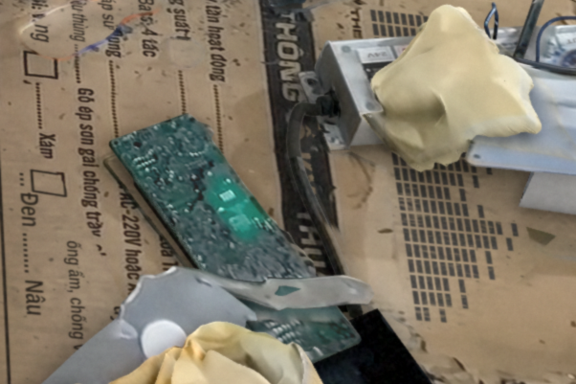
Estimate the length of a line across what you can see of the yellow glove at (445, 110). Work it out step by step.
True size ≈ 10.0 cm
Edges: (399, 156), (503, 54)
Size in the image = √((503 − 399)² + (156 − 54)²) = 146 px
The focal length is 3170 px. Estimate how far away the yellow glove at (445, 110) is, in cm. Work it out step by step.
Distance from the camera = focal length × true size ÷ size in the image = 3170 × 10.0 ÷ 146 = 217.1 cm
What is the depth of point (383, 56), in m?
2.197
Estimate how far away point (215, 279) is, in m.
2.036
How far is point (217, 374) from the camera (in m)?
1.969
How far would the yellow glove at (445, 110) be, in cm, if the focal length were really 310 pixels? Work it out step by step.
Distance from the camera = focal length × true size ÷ size in the image = 310 × 10.0 ÷ 146 = 21.2 cm
